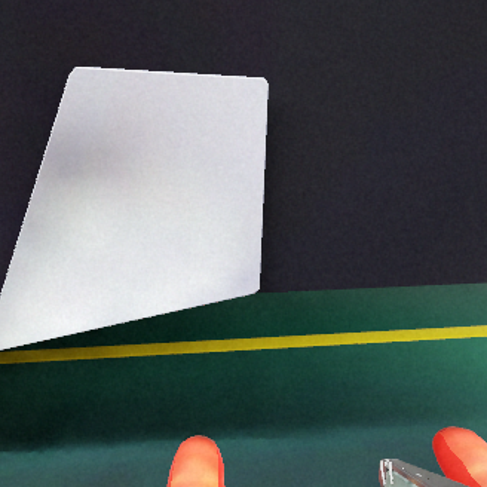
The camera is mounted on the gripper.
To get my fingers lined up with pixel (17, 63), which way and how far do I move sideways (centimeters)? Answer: 5.1 to the left
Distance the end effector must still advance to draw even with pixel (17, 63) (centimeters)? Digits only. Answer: 4.4
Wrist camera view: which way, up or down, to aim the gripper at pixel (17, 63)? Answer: up
